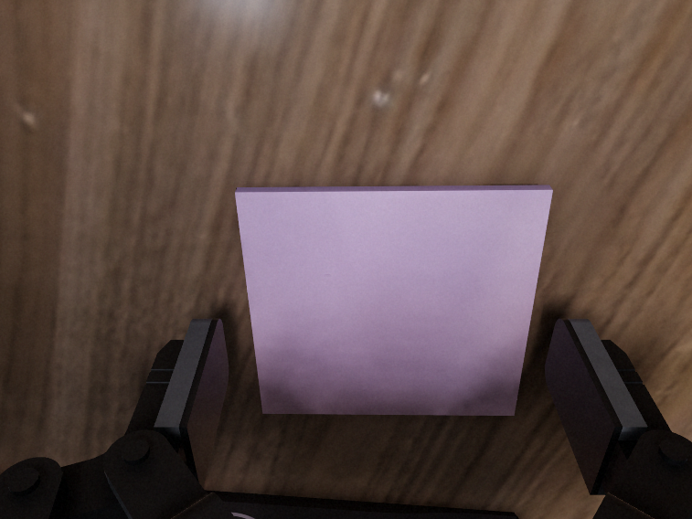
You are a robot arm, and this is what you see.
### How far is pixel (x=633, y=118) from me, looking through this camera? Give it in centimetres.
13 centimetres

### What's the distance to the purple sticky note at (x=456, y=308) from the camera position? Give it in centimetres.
16 centimetres

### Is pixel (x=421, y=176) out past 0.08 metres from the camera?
yep

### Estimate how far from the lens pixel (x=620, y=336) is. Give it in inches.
7 inches

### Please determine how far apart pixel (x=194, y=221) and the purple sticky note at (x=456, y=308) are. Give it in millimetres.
73 millimetres

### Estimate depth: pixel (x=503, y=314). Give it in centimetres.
16 centimetres

